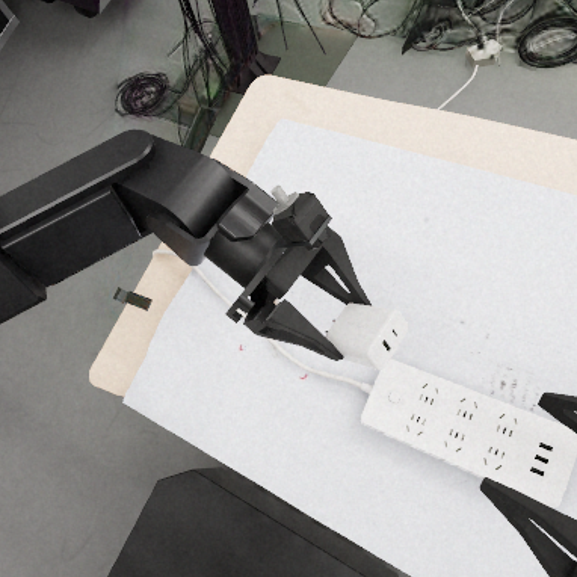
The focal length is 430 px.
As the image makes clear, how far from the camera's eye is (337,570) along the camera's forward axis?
0.796m

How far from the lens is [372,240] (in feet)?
2.070

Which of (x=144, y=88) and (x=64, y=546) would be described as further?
(x=144, y=88)

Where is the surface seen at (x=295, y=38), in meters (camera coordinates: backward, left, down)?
(-1.640, -0.009, -0.866)

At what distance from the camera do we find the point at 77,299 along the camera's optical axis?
1398 mm

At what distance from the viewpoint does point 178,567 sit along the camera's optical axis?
831 millimetres

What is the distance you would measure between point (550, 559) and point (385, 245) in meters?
0.427

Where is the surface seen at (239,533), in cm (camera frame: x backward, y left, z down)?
(-84.1, 10.3, 51.2)

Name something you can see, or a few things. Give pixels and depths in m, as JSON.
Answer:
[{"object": "white power strip", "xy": [434, 417], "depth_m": 0.508}, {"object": "white usb wall charger", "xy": [358, 342], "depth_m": 0.350}]

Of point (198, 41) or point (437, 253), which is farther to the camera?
point (198, 41)

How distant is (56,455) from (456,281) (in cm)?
122.8

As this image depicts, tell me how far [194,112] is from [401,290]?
128.1 cm

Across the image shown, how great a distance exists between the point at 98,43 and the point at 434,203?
5.880 feet

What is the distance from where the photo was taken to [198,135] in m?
1.532

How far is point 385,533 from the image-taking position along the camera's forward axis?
0.491 meters

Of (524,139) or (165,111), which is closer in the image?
(524,139)

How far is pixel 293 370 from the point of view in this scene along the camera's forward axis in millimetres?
578

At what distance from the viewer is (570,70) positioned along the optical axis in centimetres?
141.7
